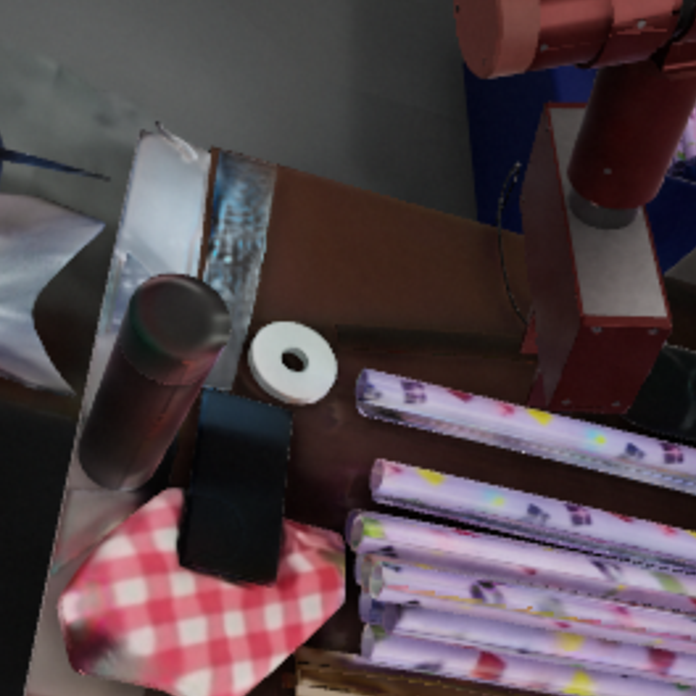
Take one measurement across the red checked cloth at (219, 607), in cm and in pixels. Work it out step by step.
True size ≈ 17.4 cm
Opposite edges: (84, 559), (305, 638)
Apparent size = sqrt((305 - 84)^2 + (638 - 559)^2) = 235 px
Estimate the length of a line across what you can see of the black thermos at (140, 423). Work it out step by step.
True size ≈ 6.1 cm
Opposite edges: (92, 404), (173, 436)
Apparent size = sqrt((173 - 92)^2 + (436 - 404)^2) = 87 px
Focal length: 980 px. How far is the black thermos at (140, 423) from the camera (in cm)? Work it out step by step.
Depth = focal length * true size / apparent size = 980 * 6.1 / 87 = 68.7 cm
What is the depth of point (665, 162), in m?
0.470
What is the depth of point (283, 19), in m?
2.406
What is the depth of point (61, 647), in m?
0.676
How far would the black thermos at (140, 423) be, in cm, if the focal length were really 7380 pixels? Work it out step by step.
Depth = focal length * true size / apparent size = 7380 * 6.1 / 87 = 517.4 cm
